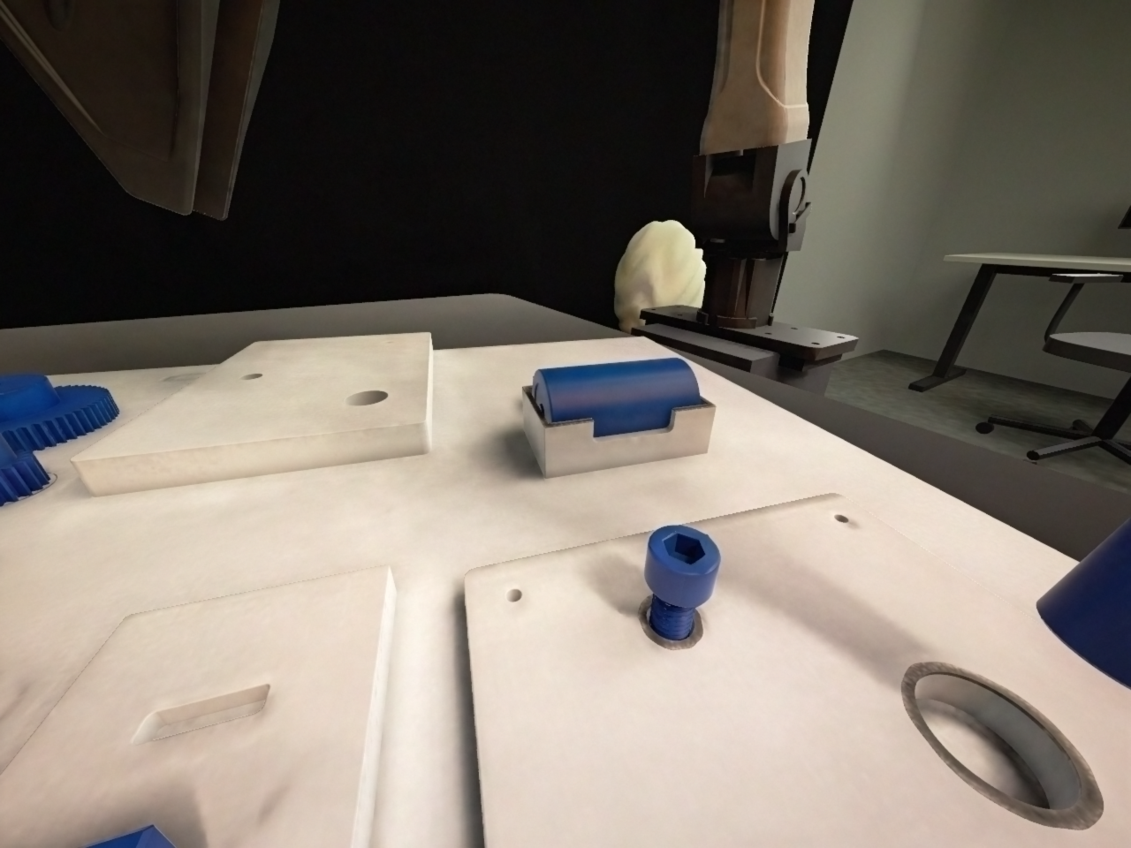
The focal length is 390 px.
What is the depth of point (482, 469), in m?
0.144
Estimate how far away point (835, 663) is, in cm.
7.1
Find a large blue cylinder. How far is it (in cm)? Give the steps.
Position in the image: (624, 383)
Opposite edges: (613, 363), (619, 434)
Size in pixels = √((619 − 613)² + (434 − 363)²) = 71 px
Real size ≈ 2.7 cm
Distance = focal length × real size ÷ size in pixels = 390 × 2.7 ÷ 71 = 14.8 cm
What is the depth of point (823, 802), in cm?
5.4
